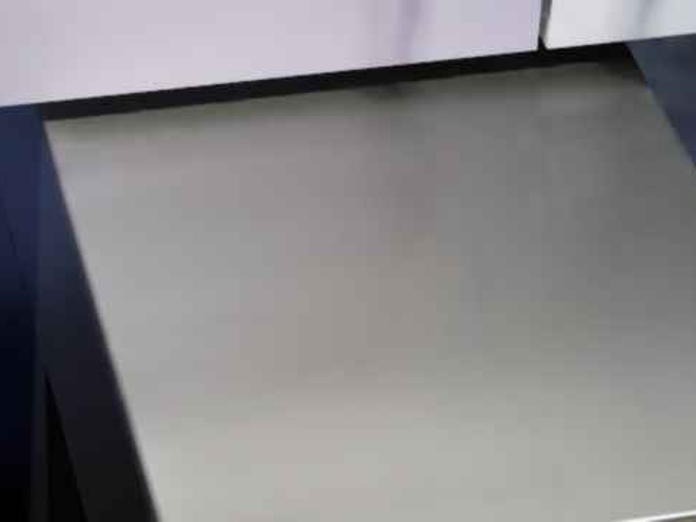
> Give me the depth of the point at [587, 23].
It's roughly 110.8 cm from the lens.
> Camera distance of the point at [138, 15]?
The point at [138, 15] sits about 105.9 cm away.
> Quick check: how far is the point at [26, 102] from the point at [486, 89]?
I'd say 16.4 cm.
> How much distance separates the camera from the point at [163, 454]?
It's roughly 94.7 cm from the lens.
